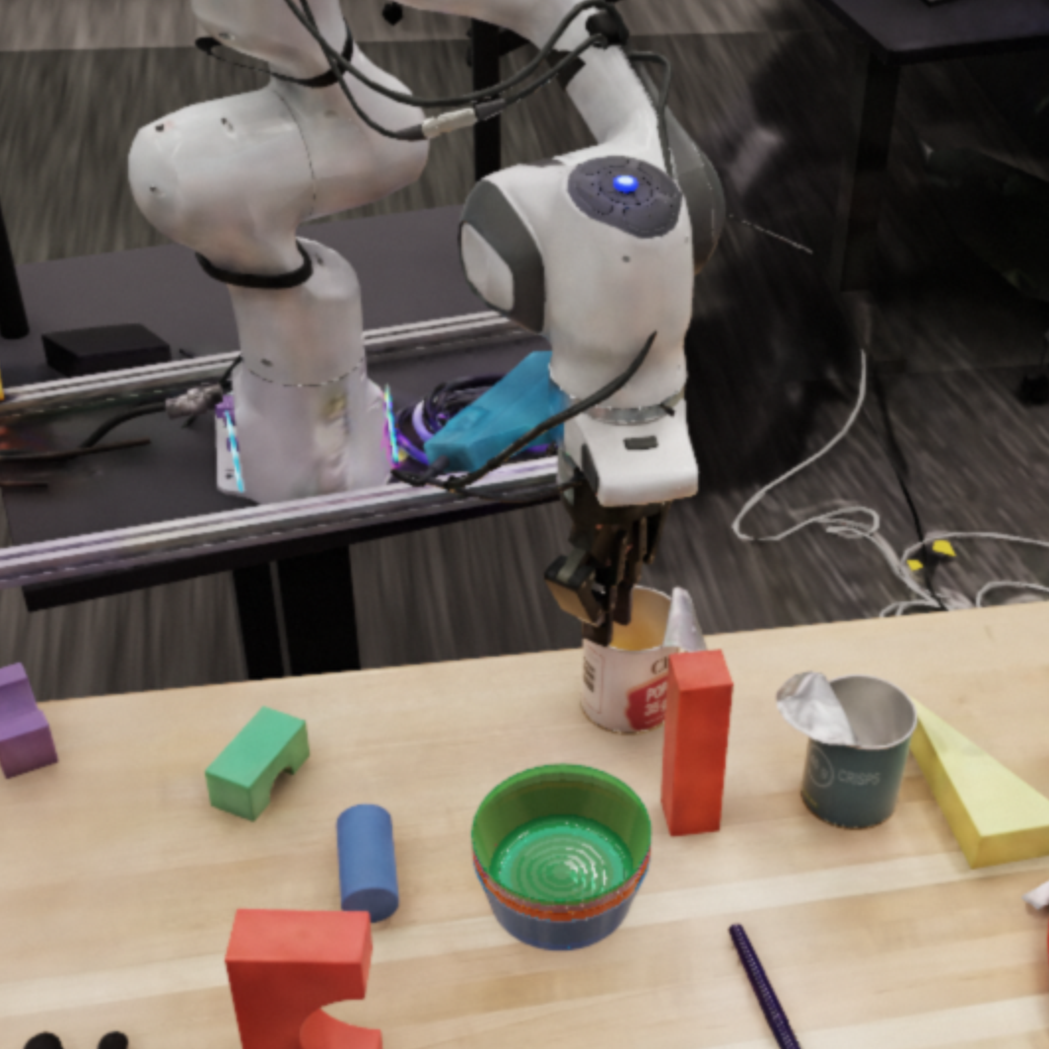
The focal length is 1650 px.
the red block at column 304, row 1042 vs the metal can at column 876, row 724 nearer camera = red block
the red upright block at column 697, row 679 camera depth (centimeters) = 110.4
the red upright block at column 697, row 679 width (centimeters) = 4.6
